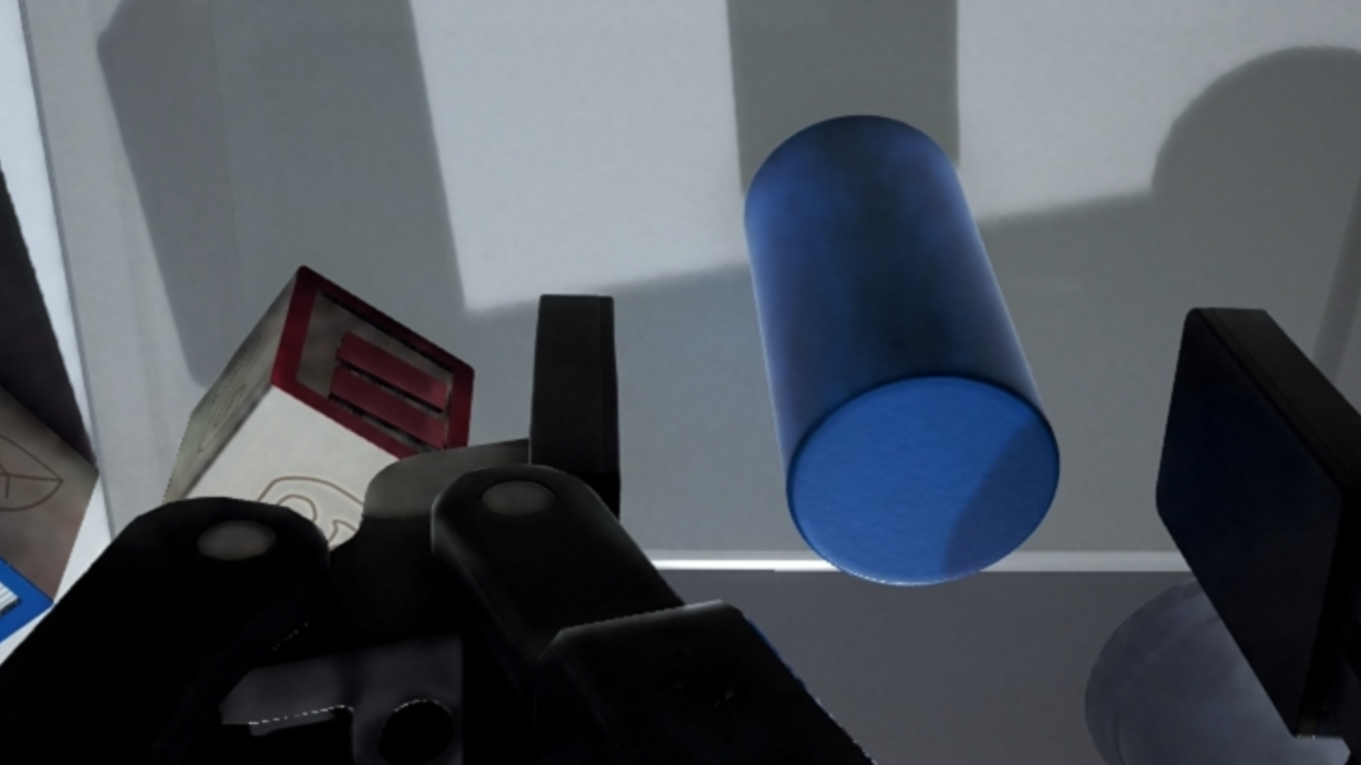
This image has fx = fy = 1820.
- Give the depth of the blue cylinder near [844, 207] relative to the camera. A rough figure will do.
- About 22 centimetres
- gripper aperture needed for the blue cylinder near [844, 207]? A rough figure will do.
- About 3 centimetres
